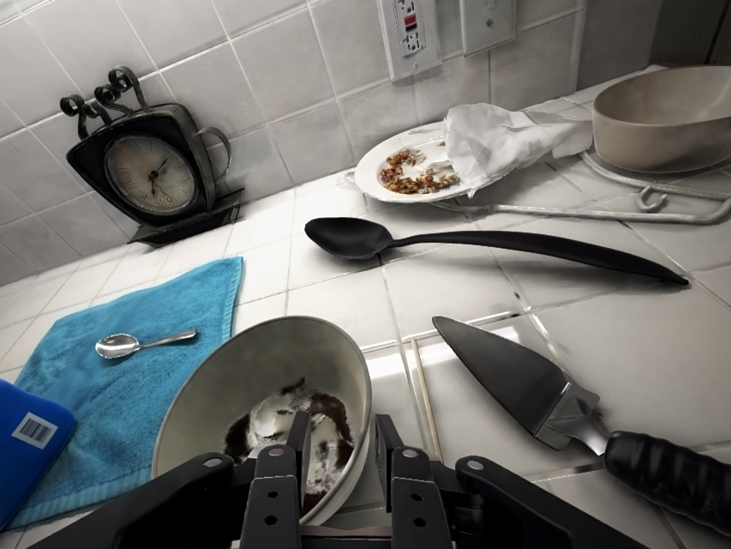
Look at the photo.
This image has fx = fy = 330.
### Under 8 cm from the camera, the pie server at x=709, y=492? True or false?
false

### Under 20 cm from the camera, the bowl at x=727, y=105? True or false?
false

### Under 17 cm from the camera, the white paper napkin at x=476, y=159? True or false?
false

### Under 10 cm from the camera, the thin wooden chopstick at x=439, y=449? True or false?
false

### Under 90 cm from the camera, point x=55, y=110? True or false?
true

